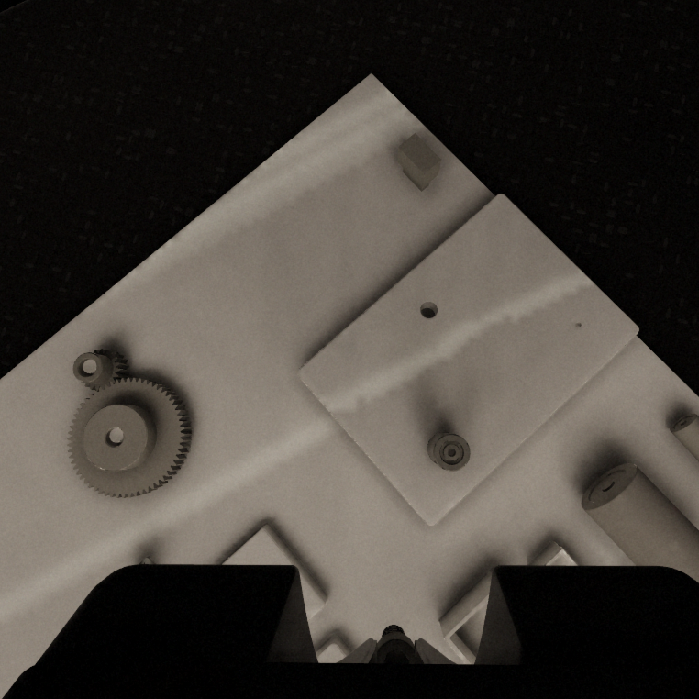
Of the large grey cylinder seen at [632, 521] and the large grey gear seen at [168, 433], the one nearer the lens is the large grey cylinder.
From the viewpoint of this photo, the spot at [96, 37] is 319 millimeters away.
Depth-wise, of the spot at [213, 104] and the spot at [44, 613], the nearer is the spot at [44, 613].
